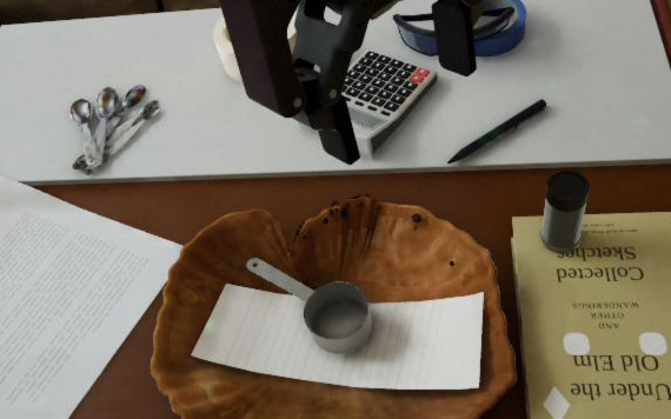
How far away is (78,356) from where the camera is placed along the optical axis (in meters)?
0.63

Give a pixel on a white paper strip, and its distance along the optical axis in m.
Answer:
(237,323), 0.602 m

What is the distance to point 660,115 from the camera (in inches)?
26.83

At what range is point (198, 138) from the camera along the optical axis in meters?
0.77

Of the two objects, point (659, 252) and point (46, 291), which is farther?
point (46, 291)

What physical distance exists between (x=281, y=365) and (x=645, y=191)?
372 mm

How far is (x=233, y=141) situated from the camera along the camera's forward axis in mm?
760

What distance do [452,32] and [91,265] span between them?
484 millimetres

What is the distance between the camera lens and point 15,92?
0.88m

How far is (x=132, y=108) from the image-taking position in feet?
2.70

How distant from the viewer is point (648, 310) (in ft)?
1.75

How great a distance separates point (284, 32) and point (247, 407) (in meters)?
0.37

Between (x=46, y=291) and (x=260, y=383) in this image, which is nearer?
(x=260, y=383)

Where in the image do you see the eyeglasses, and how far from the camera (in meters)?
(412, 33), 0.781 meters

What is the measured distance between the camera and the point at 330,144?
0.33 metres

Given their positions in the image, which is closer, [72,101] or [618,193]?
[618,193]

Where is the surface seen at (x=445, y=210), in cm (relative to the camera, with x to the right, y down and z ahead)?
(10.7, 0.1, 66.5)

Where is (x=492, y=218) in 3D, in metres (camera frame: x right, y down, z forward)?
(0.149, 0.008, 0.650)

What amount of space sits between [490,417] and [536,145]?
0.930ft
